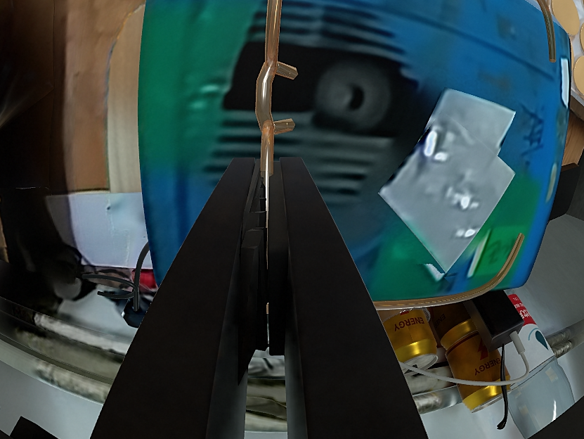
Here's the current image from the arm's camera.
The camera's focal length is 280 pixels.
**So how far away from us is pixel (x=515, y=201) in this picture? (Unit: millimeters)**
About 119 millimeters from the camera.

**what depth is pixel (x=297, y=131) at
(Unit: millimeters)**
Approximately 100 millimeters.

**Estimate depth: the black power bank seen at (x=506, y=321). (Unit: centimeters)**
It's roughly 21.1 centimeters from the lens.

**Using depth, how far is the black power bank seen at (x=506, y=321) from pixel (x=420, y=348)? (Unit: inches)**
Somewhere around 3.8 inches.

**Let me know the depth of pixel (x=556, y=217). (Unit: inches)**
Depth: 11.1 inches.

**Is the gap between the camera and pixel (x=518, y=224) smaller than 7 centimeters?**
no

